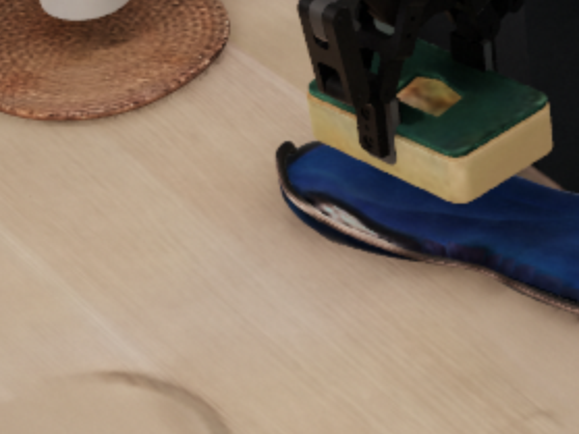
Which of these is closer to the viewer: the brown woven coaster at x=79, y=63 or the spot at pixel x=387, y=94? the spot at pixel x=387, y=94
Compute the depth of the spot at pixel x=316, y=248 in camera coordinates. 1.8 m
What's the depth of the spot at pixel x=135, y=32 in this frame? 2.0 m
